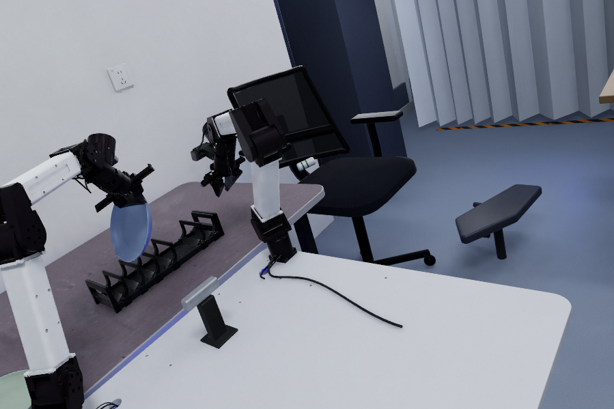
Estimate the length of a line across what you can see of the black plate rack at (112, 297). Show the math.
Real size: about 41.1 cm
Edges: (94, 301), (219, 220)
Size in the image = sqrt((219 - 94)^2 + (301 - 220)^2) = 149 px
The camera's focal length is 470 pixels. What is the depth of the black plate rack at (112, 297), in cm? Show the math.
Distance = focal length * real size / size in the image = 470 * 41.1 / 149 = 129.6 cm
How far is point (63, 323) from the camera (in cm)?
122.5
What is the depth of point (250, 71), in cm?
245.1
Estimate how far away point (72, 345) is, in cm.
111.7
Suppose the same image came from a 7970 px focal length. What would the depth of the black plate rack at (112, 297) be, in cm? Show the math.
Distance = focal length * real size / size in the image = 7970 * 41.1 / 149 = 2198.4 cm
